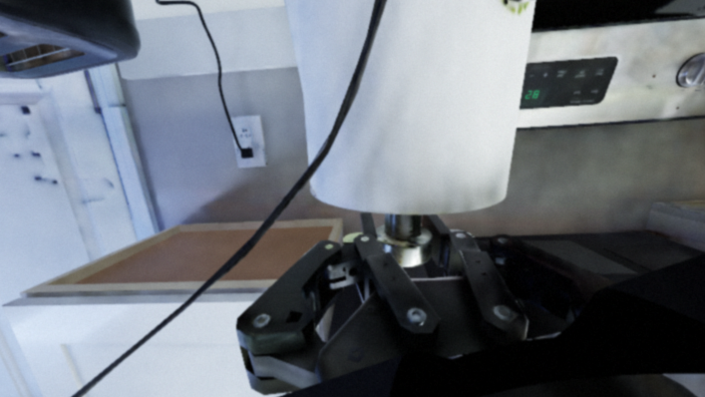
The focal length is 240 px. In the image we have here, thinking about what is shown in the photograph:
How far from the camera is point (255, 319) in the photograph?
76 mm

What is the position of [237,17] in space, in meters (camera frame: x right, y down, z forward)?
(-0.243, -0.384, 0.530)

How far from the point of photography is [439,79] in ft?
0.264

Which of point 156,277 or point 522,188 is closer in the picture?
point 156,277

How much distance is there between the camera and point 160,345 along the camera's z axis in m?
0.362

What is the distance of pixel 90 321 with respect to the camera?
1.157ft

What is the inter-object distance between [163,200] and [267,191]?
0.958 ft

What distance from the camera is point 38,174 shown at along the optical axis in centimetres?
61.4

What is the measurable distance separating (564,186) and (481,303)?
70.5 cm

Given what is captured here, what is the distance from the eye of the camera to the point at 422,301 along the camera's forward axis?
75mm

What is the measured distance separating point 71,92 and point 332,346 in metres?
0.897

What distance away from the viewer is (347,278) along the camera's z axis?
0.121 m

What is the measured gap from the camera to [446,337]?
0.231ft

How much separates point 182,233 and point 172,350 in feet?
1.218

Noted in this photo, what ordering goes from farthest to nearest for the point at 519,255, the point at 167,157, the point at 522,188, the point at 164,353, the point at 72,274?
1. the point at 167,157
2. the point at 522,188
3. the point at 72,274
4. the point at 164,353
5. the point at 519,255

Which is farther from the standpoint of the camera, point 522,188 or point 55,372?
point 522,188

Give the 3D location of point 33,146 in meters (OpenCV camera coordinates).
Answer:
(-0.765, -0.124, 0.601)

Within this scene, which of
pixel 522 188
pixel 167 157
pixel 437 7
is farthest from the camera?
pixel 167 157

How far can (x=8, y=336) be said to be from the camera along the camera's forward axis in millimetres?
671

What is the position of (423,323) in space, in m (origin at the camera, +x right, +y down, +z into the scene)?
(0.020, 0.035, 0.068)

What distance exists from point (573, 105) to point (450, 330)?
0.567 meters

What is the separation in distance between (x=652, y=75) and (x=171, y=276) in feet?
2.981

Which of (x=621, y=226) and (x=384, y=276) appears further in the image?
(x=621, y=226)
